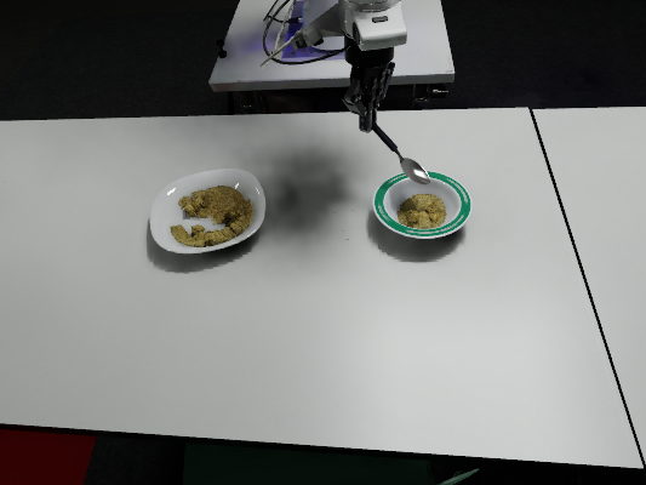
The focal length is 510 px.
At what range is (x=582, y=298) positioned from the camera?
78.7 cm

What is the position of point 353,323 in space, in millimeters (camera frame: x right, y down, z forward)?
(46, 124, 785)

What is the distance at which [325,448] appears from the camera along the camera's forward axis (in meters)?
0.67

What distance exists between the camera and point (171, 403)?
2.352 feet

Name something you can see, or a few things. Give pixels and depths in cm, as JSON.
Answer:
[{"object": "green-rimmed white bowl", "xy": [389, 188], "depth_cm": 91.1}, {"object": "black-handled spoon", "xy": [411, 166], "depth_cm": 88.8}]

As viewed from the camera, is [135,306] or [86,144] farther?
[86,144]

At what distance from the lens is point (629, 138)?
3.349ft

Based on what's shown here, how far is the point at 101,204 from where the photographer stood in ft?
3.31

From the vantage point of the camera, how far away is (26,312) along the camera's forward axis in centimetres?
84.2

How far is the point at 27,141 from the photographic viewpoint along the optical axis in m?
1.18

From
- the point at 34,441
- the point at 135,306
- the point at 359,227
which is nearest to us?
the point at 135,306

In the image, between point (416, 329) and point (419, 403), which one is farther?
point (416, 329)

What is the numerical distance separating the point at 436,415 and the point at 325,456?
338mm

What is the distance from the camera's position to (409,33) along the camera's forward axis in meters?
1.33

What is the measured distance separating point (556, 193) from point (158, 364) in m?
0.76

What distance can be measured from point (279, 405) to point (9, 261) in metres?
0.60

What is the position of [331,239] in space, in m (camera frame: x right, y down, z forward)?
(0.015, -0.005, 0.903)

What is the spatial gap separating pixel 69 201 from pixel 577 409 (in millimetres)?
966
